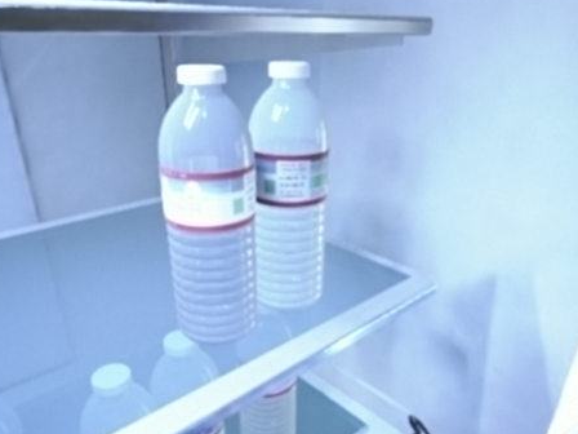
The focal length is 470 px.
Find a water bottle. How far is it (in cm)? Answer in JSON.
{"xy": [205, 128], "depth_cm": 29.0}
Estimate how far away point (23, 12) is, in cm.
19.9
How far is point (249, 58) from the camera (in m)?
0.566
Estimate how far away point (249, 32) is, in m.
0.276
